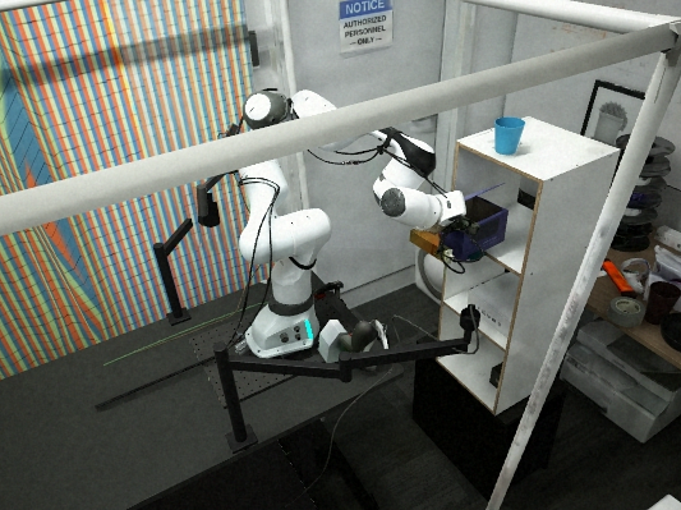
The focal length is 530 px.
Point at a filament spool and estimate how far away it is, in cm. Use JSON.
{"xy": [649, 198], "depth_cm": 209.9}
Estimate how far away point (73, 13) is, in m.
1.71
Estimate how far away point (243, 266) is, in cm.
252.9
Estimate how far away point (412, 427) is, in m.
2.41
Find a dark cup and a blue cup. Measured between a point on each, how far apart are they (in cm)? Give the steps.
Dark cup: pixel (666, 295), depth ≈ 181.8 cm
Blue cup: pixel (505, 134), depth ≈ 140.9 cm
Gap in the image plane ≈ 83.3 cm
Depth gap = 181.8 - 140.9 = 40.9 cm
Straight-line distance = √(gap in the image plane² + depth gap²) = √(83.3² + 40.9²) = 92.8 cm
